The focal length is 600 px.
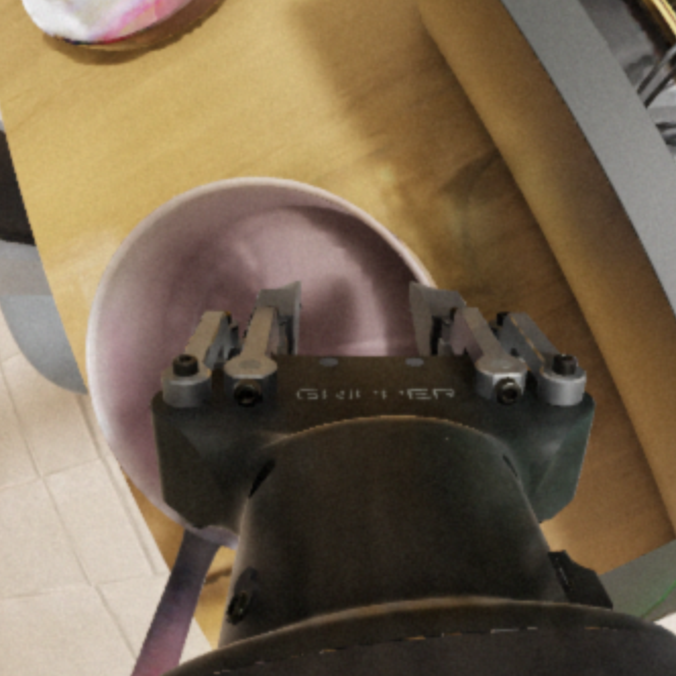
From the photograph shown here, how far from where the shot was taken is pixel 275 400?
122 mm

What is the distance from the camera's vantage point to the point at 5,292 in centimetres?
73.4

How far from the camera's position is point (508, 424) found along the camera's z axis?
113mm

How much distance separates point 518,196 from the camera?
1.065 feet

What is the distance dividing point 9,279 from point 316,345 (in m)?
0.529

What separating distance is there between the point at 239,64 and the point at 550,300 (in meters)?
0.242

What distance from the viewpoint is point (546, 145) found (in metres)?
0.194

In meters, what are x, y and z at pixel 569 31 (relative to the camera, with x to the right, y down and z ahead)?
(0.064, -0.080, 0.139)

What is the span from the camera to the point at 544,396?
0.392 ft

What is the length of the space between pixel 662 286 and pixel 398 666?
137 mm

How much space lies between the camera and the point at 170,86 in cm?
36.4

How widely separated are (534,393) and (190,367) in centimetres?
7.1

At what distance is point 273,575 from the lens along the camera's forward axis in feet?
0.225

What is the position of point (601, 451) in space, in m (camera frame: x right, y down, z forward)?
(0.154, 0.072, 0.331)

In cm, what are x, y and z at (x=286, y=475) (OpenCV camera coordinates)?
(-0.7, 2.0, 8.8)

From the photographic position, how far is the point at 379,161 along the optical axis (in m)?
0.340
